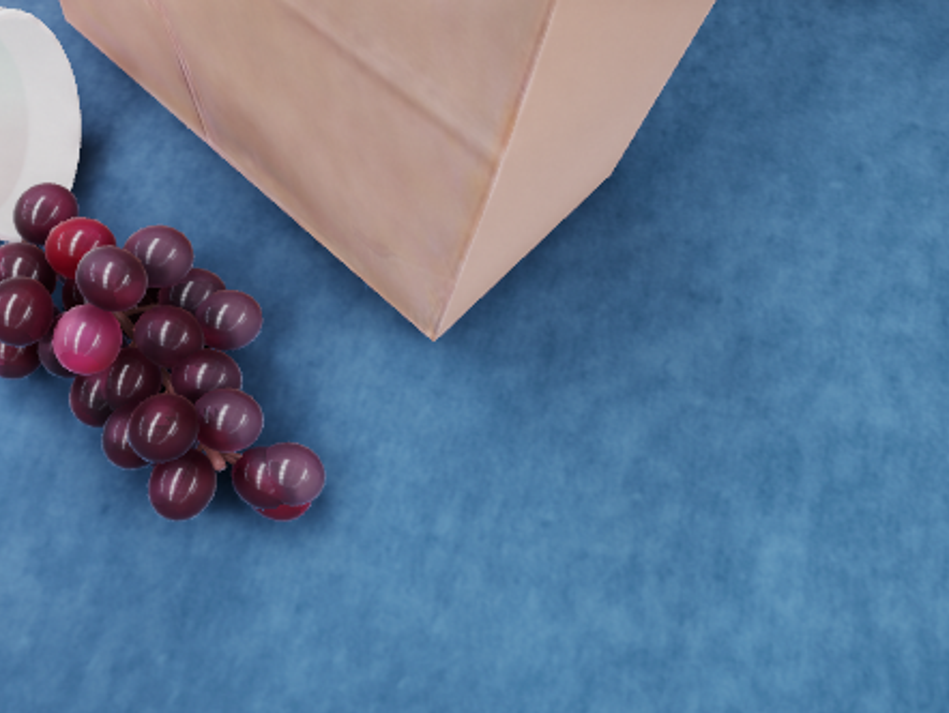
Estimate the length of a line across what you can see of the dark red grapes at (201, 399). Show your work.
Actual size ≈ 13.0 cm
Opposite edges: (17, 242), (315, 497)
Size in pixels = sqrt((315 - 17)^2 + (497 - 242)^2) = 392 px
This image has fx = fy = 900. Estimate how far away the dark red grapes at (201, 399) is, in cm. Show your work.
Depth = focal length * actual size / size in pixels = 900 * 13.0 / 392 = 29.8 cm
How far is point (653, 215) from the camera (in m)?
0.37
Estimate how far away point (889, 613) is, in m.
0.31
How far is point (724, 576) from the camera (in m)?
0.31
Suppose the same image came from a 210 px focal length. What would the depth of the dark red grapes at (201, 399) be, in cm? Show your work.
Depth = focal length * actual size / size in pixels = 210 * 13.0 / 392 = 7.0 cm
